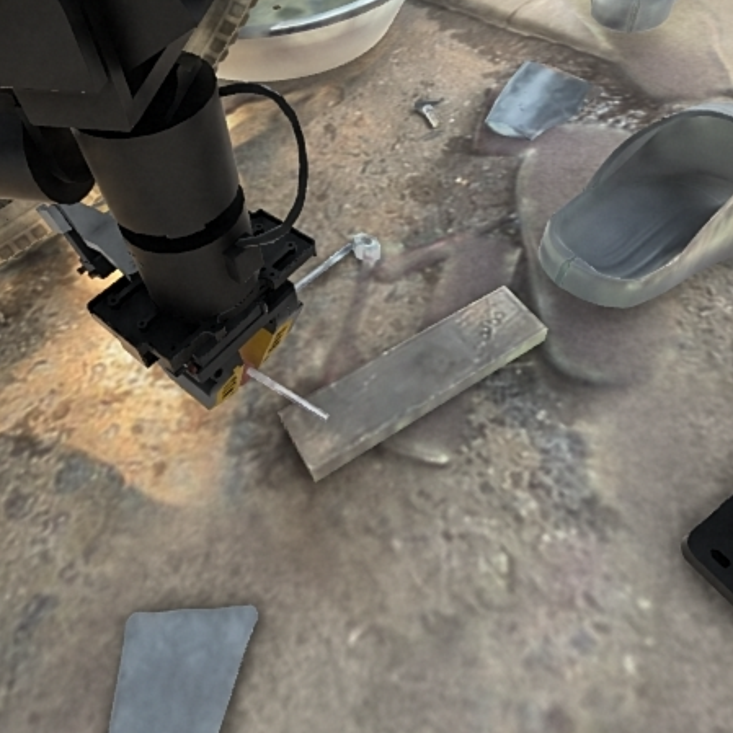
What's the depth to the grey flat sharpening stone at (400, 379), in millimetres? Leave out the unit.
419
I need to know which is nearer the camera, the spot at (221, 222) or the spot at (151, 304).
spot at (221, 222)
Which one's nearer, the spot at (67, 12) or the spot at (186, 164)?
spot at (67, 12)
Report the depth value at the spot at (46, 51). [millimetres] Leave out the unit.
150
